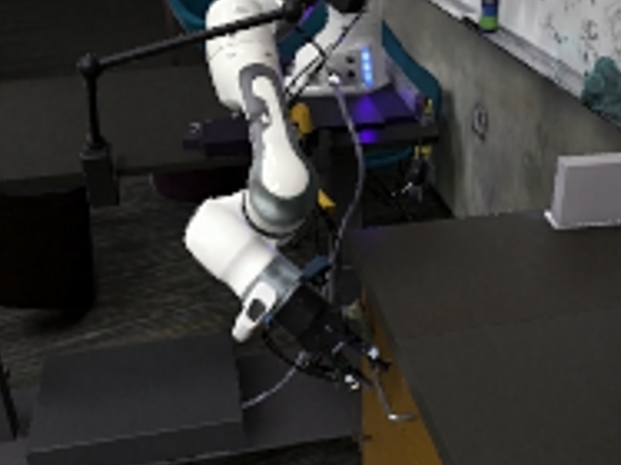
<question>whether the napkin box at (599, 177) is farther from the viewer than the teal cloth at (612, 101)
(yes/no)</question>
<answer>No.</answer>
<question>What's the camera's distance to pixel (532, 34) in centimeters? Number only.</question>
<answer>220</answer>
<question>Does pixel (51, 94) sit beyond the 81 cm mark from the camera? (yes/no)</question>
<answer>Yes.</answer>
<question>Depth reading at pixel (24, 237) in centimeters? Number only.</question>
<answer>249</answer>
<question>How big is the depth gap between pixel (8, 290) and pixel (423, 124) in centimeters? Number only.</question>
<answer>116</answer>
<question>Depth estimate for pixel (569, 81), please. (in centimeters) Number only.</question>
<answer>198</answer>
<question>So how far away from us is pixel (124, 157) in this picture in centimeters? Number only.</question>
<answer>141</answer>
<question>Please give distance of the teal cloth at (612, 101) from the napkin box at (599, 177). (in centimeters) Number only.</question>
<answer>60</answer>
